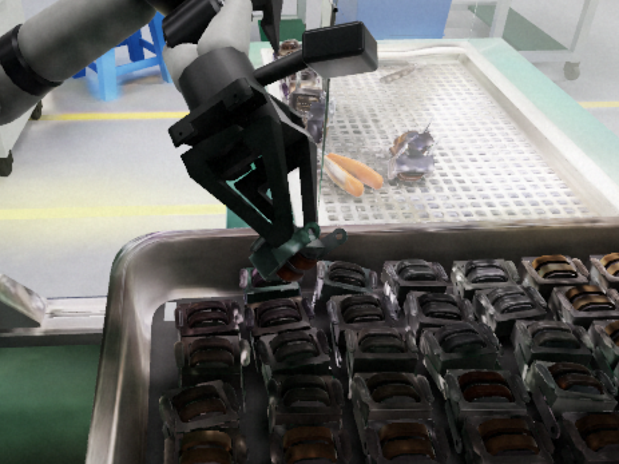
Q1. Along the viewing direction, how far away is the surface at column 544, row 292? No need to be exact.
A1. Depth: 21 in.

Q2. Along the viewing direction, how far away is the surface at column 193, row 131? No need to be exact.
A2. Depth: 15 in.

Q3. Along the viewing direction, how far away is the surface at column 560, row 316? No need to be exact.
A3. Depth: 20 in.

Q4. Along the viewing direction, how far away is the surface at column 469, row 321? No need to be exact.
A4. Depth: 19 in.

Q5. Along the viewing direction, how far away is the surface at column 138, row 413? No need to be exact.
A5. Depth: 16 in.

